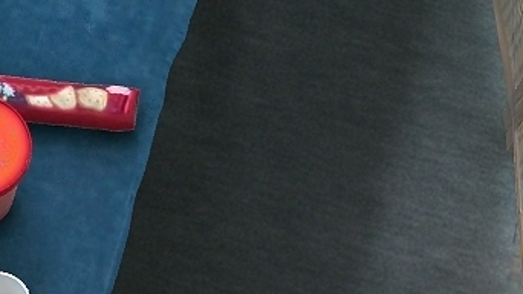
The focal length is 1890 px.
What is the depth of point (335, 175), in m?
2.930
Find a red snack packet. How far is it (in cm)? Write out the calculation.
Position in the image: (92, 104)
Opposite edges: (40, 123), (44, 79)
Size in the image = √((44 - 40)² + (123 - 79)²) = 44 px
Real size ≈ 5.0 cm
Distance from the camera = focal length × real size / size in the image = 1890 × 5.0 / 44 = 214.8 cm
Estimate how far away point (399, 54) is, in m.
3.024
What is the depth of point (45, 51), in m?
2.126
